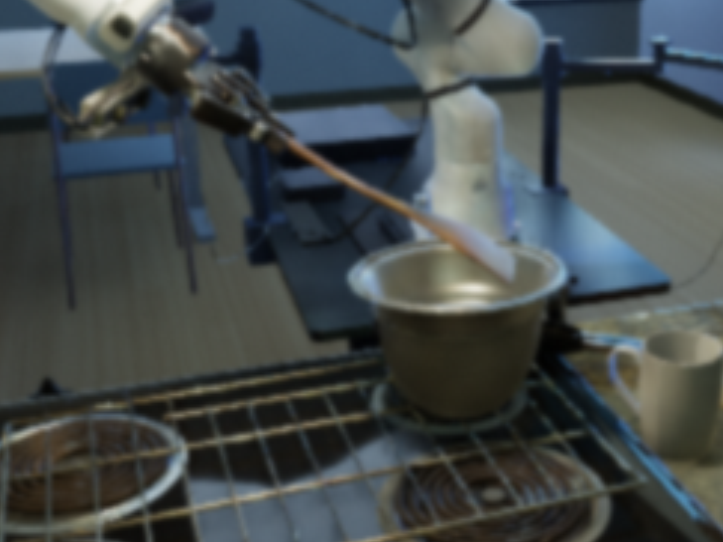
How far away does the deep metal bowl at x=429, y=370 sit from the point where this was shot? Reply in plain English.
=> The deep metal bowl at x=429, y=370 sits about 1.22 m away.
distance camera the white mug at x=667, y=427
Reply in plain English.
=> About 1.22 m from the camera.
Work out which of pixel x=584, y=296 and the brown spatula at x=489, y=254 is closer to the camera. Reply in plain English.
=> Looks like the brown spatula at x=489, y=254.
I'd like the distance from the camera to pixel x=709, y=308. Reply in plain English.
=> The camera is 1.62 m from pixel x=709, y=308.
Please estimate how far the deep metal bowl at x=429, y=370 lies from the brown spatula at x=489, y=254. Reply in plain English.
=> 0.14 m
